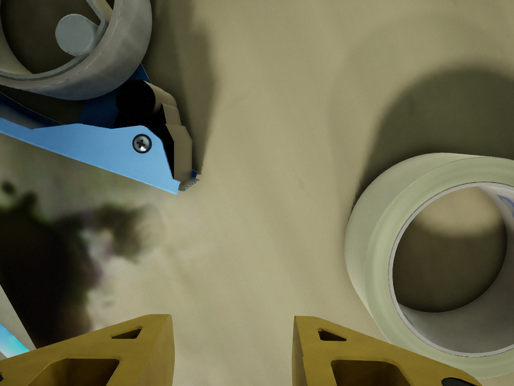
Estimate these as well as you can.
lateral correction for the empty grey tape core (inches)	2.5 left
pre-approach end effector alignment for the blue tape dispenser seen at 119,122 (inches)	2.2 left, then 0.2 up
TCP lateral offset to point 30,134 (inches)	3.5 left
